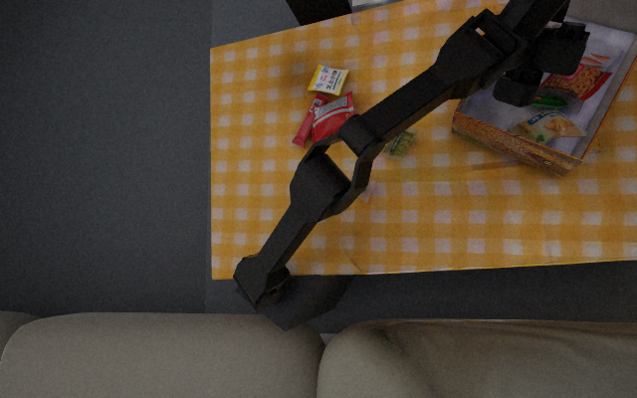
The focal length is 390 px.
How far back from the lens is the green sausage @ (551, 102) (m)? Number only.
0.684

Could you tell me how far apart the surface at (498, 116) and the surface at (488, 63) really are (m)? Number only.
0.286

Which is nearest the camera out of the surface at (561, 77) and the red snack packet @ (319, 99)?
surface at (561, 77)

